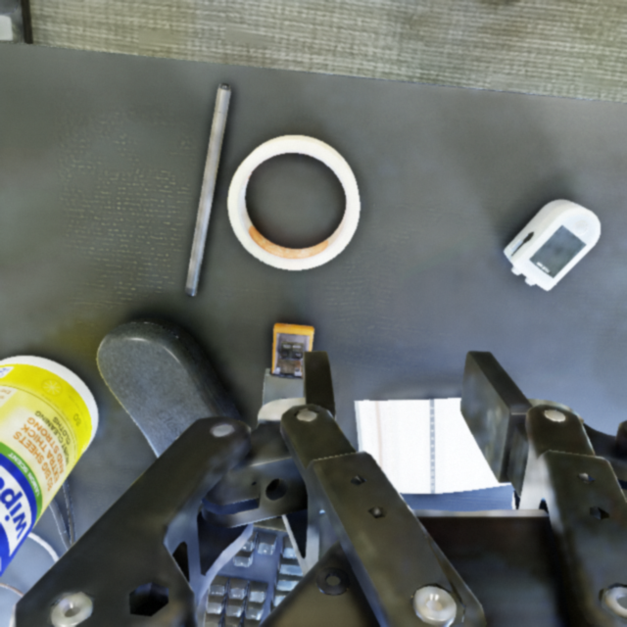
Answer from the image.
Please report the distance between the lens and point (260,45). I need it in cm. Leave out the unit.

103.1

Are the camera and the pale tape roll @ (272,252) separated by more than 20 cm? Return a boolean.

True

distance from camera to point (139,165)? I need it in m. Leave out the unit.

0.409

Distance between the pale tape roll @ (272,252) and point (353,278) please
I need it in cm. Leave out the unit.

7.0

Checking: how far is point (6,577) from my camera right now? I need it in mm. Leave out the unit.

588

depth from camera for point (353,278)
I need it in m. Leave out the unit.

0.439

